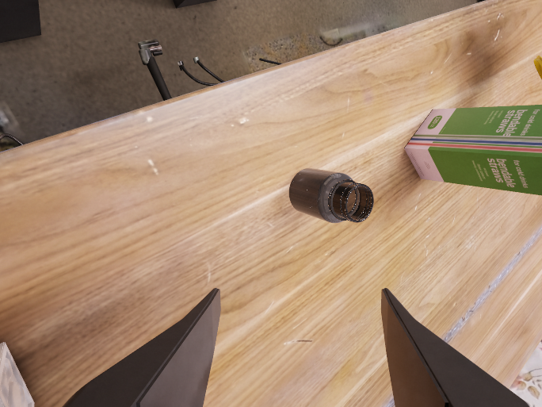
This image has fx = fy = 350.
How much should the end effector move right or left, up or down, and forward or back to get to the green straw box at (503,139)?
201 mm right / 69 mm up / 209 mm forward
Gripper pointing at the dark medicine bottle with under 12 mm of offset from its axis?
nope
right of the claw: pixel (55,388)?
nope
What's the depth to the dark medicine bottle?
about 312 mm
Relative to my gripper, is pixel (406,163) on the left or the right?
right
Looking down the gripper's axis, how far ahead of the tips is pixel (406,163)?
about 297 mm
Determine the axial distance between the fingertips and pixel (55,388).
about 75 mm
